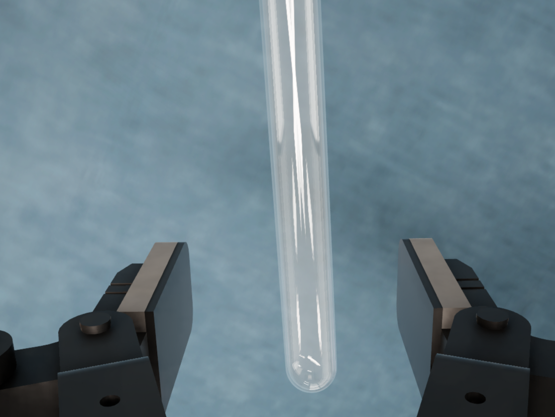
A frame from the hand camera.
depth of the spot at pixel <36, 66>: 24 cm.
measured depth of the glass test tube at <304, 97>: 22 cm.
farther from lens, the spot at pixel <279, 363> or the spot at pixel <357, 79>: The spot at pixel <279, 363>.
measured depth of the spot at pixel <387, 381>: 28 cm.
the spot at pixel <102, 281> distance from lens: 26 cm.
